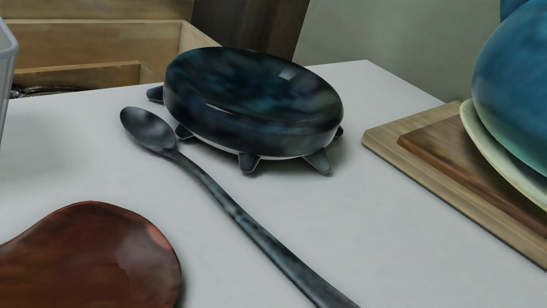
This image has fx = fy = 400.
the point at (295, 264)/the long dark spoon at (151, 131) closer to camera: the point at (295, 264)
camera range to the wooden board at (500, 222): 268 mm
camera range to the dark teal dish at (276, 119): 274 mm
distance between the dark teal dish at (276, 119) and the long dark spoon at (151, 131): 83 mm
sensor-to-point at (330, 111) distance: 282 mm
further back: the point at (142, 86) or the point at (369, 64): the point at (369, 64)
